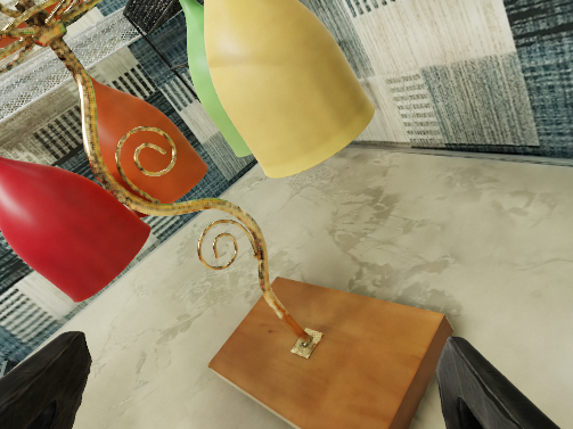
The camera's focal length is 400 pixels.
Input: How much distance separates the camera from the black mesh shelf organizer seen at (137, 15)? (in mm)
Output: ~666 mm
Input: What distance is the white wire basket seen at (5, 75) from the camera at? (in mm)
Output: ~652 mm
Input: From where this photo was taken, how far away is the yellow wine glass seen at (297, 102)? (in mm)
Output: ~210 mm
